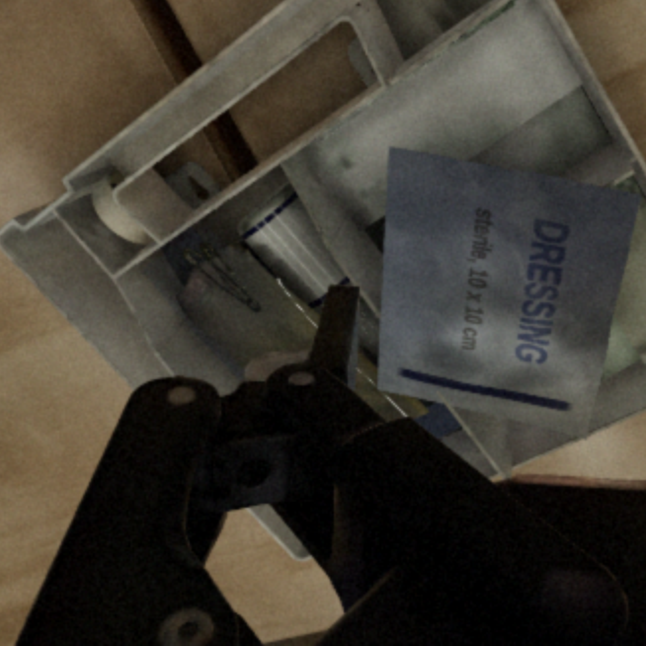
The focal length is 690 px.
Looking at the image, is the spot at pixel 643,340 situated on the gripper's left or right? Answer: Right
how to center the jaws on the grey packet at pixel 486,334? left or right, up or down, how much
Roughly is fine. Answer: Left: 0 cm, down: 4 cm
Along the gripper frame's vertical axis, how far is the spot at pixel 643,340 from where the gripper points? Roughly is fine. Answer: Down: 6 cm
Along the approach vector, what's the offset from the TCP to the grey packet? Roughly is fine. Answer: Approximately 6 cm
